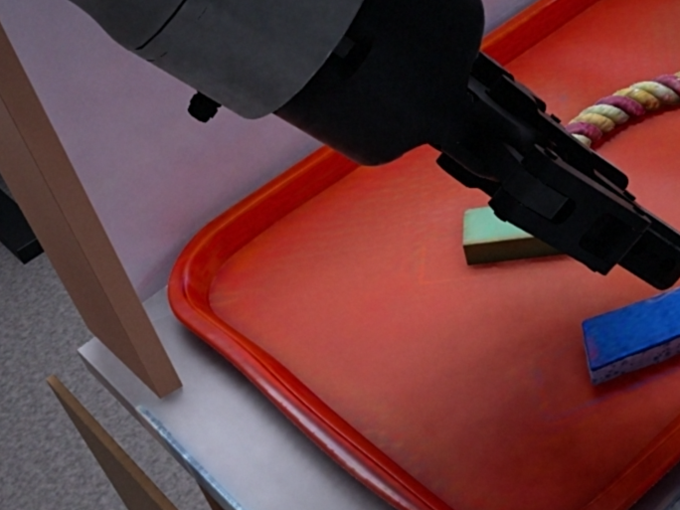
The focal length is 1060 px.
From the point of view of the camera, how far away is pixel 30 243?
198.5 centimetres

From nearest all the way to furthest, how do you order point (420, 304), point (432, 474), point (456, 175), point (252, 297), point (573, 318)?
point (456, 175), point (432, 474), point (573, 318), point (420, 304), point (252, 297)

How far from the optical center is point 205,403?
524 mm

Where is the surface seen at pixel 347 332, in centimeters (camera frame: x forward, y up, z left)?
(52.6, -3.8, -0.4)

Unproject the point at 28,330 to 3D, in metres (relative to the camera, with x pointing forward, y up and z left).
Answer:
(1.840, -0.131, 0.539)

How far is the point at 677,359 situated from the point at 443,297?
0.391 feet

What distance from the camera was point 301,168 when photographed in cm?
62.0

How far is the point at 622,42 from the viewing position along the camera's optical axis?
66.2 cm

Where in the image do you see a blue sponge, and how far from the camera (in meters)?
(637,333), 0.457 meters

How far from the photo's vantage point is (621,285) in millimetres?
502

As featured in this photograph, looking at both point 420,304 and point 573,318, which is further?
point 420,304

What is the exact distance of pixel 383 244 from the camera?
57.2 cm

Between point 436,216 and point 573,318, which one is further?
point 436,216

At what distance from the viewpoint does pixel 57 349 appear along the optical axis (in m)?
1.781

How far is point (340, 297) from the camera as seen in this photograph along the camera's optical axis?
547 mm

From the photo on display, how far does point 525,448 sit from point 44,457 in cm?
128.1

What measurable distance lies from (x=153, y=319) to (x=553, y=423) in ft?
0.777

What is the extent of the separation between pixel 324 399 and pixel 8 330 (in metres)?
1.475
